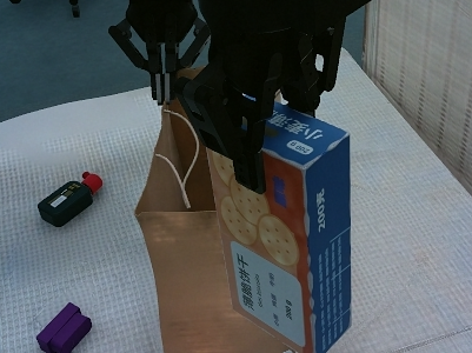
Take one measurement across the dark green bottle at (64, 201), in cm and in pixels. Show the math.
Actual span ≈ 5.2 cm
Edge pixels: (56, 190), (75, 216)
Span in the image = √((75 - 56)² + (216 - 190)²) = 32 px
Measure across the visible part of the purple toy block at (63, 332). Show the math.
Actual span ≈ 4.4 cm
Edge pixels: (51, 321), (76, 344)
Span in the image = √((76 - 51)² + (344 - 321)²) = 34 px
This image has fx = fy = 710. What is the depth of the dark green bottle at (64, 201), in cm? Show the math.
Depth = focal length · actual span / span in the image = 710 · 5.2 / 32 = 115.4 cm
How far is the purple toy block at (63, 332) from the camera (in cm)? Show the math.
Depth = focal length · actual span / span in the image = 710 · 4.4 / 34 = 91.9 cm
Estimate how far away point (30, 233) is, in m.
1.071
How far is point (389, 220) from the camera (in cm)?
106.6
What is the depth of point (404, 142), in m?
1.213
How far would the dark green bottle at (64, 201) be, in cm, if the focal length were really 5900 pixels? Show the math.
Depth = focal length · actual span / span in the image = 5900 · 5.2 / 32 = 958.8 cm
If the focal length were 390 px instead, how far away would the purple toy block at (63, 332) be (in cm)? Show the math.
Depth = focal length · actual span / span in the image = 390 · 4.4 / 34 = 50.5 cm
